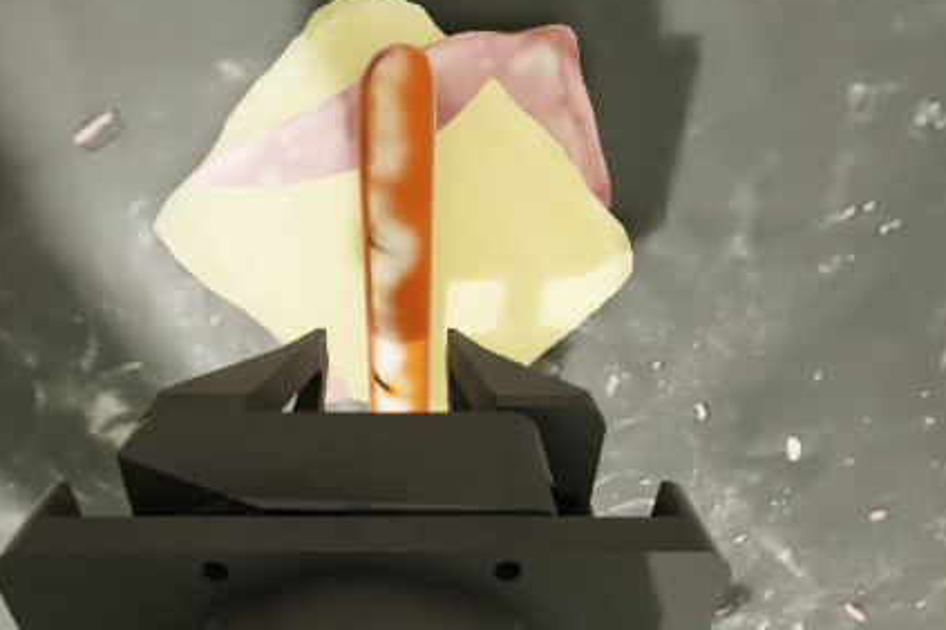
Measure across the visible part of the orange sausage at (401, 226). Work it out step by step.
True size ≈ 2.3 cm
Opposite edges: (362, 226), (433, 226)
Size in the image = 433 - 362 = 71 px
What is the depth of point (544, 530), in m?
0.080
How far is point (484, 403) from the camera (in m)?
0.113
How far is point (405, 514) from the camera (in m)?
0.082
